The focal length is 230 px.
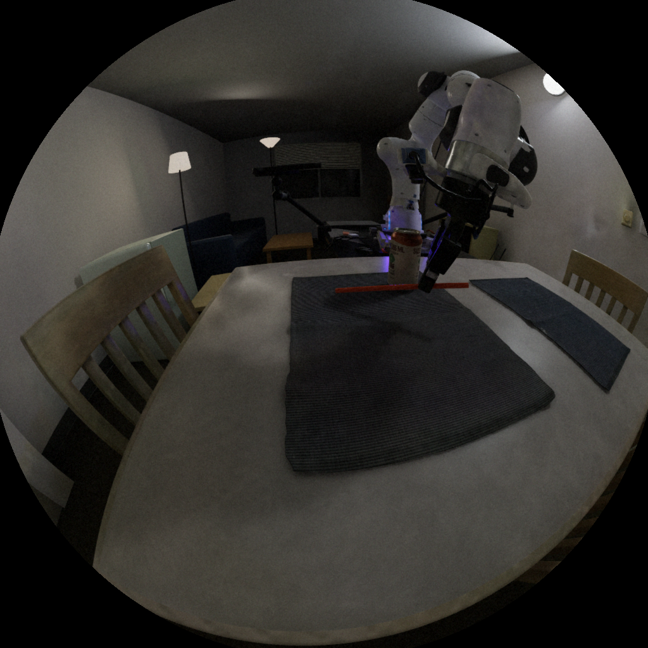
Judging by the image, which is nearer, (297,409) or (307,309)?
(297,409)

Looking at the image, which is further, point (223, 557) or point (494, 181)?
point (494, 181)

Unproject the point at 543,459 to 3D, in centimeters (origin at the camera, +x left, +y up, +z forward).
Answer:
(-21.8, -13.5, 12.6)

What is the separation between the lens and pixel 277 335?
33.7 cm

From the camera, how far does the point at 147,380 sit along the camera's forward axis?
1245 millimetres

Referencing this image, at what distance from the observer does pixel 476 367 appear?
250 mm

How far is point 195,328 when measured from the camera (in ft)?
1.19

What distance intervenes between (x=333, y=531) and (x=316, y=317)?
300 millimetres

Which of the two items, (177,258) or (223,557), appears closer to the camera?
(223,557)

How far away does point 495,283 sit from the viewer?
1.646ft

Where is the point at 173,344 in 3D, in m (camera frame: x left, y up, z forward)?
(1.037, -0.141, 1.354)

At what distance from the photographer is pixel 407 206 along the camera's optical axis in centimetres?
75.9

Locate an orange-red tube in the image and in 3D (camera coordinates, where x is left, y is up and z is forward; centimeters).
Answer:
(381, 288), at (-9.5, 5.9, 36.8)

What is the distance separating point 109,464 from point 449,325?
1.56 m

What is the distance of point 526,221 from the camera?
1.28 meters

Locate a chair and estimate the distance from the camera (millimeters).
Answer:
[112, 305], 302 millimeters

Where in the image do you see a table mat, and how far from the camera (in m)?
(364,360), 0.279 m

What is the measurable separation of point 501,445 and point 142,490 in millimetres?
341

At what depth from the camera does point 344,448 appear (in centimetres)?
17.9

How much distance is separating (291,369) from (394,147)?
0.81 meters
